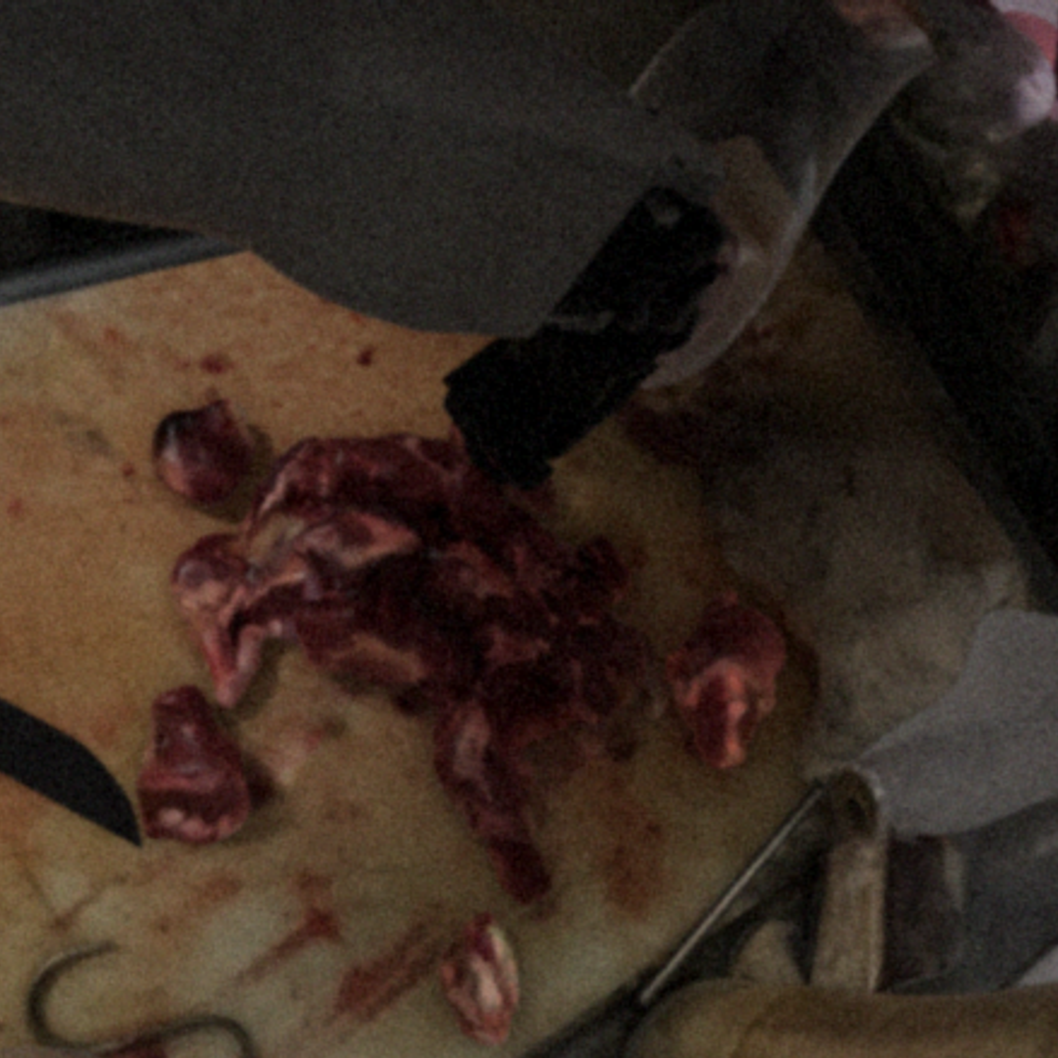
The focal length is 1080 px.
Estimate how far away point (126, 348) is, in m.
0.600
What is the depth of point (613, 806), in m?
0.624
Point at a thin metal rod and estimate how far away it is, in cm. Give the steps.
Location: (815, 798)
Edge pixels: (640, 1002), (819, 790)
Size in the image = sqrt((819 - 640)**2 + (1002 - 790)**2) = 277 px
Real size ~ 16.5 cm
Distance = focal length * real size / size in the image = 1080 * 16.5 / 277 = 64.3 cm
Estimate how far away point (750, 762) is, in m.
0.669
